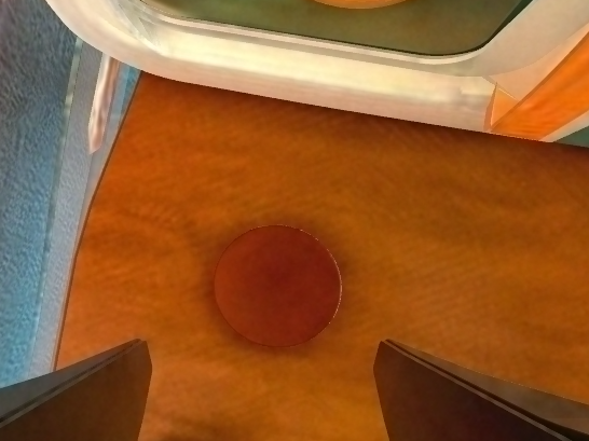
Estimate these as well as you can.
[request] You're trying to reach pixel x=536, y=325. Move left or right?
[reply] right
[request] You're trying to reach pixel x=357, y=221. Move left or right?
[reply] right
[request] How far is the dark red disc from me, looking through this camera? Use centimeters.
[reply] 16.0 cm
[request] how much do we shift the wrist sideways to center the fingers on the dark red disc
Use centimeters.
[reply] 1.0 cm to the right
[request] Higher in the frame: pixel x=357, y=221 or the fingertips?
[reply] pixel x=357, y=221
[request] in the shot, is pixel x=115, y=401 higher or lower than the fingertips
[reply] lower
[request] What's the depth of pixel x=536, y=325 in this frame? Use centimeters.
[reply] 17.4 cm
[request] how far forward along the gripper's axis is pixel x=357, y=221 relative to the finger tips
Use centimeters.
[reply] 6.7 cm
